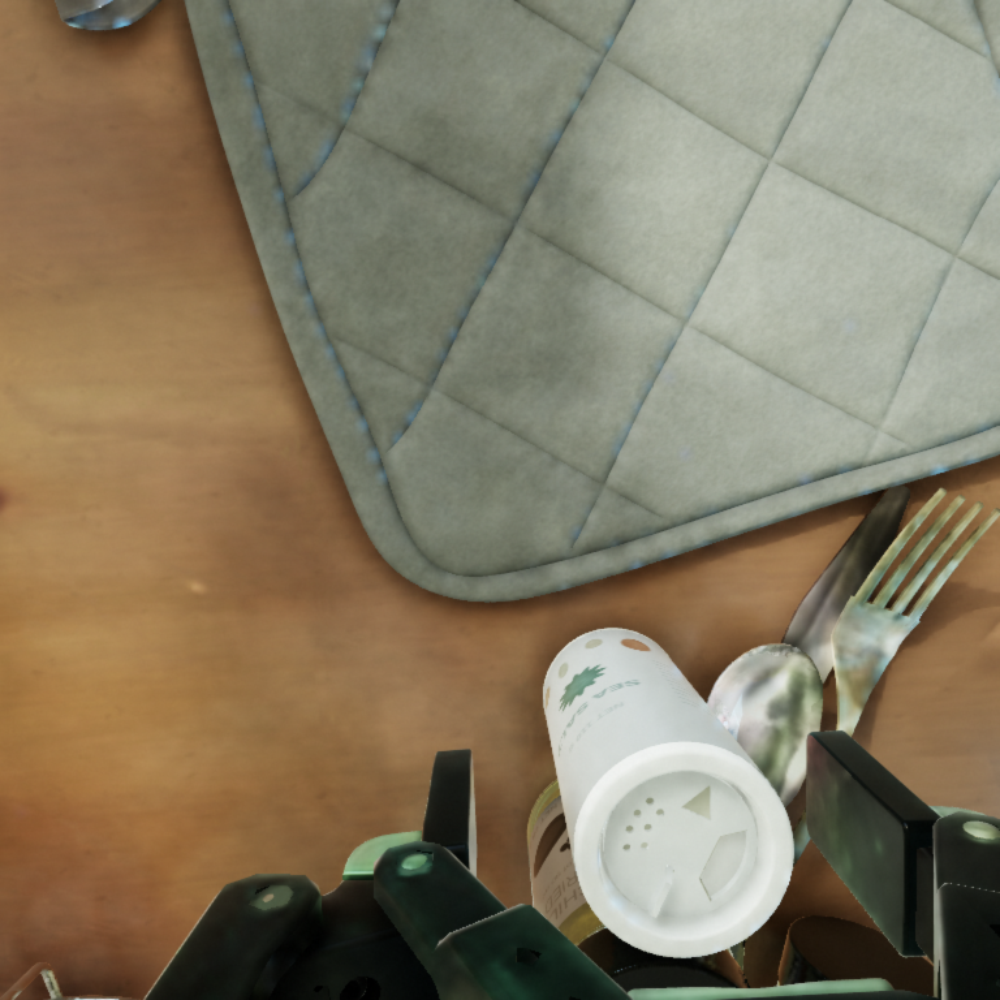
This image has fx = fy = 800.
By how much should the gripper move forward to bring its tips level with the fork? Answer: roughly 0.069 meters
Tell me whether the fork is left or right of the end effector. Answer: right
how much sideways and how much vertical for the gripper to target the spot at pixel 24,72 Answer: 0.158 meters to the left; 0.170 meters up
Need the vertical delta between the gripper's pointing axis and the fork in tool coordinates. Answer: 0.006 meters up
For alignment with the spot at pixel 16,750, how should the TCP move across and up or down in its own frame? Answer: 0.171 meters to the left; 0.024 meters down
